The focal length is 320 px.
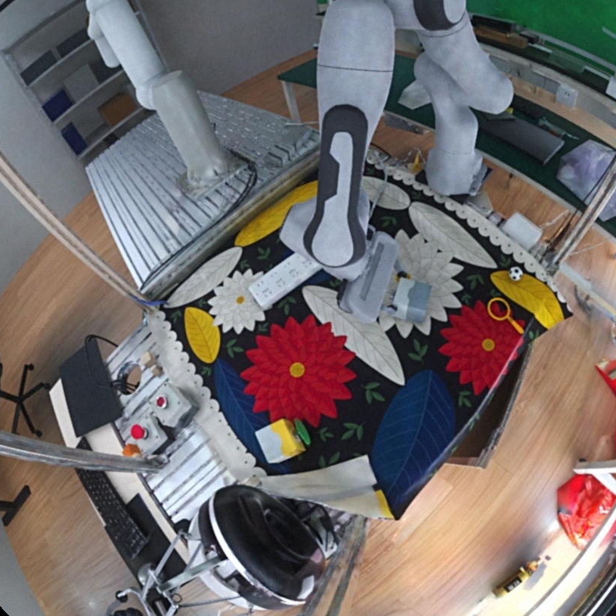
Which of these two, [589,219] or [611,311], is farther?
[611,311]

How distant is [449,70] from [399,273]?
0.461 m

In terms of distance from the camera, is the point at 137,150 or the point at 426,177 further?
the point at 137,150

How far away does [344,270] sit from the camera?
1.986 feet

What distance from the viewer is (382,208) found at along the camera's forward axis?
86.6cm

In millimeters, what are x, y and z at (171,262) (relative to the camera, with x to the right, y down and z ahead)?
(-398, -126, 859)

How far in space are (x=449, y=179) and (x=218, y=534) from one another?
3.067ft

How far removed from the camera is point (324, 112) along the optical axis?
36.6 cm

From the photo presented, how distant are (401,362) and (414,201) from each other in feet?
1.541

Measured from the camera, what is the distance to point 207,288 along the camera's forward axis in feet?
2.860

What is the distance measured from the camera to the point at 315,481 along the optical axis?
581 mm

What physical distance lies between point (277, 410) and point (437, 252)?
0.553 m

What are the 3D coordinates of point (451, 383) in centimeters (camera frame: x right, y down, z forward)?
(30.4, 16.6, 62.0)

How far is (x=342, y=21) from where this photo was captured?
0.282 meters

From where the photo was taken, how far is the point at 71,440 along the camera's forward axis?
0.747m

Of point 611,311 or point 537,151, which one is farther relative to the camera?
point 611,311

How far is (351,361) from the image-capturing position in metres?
0.694

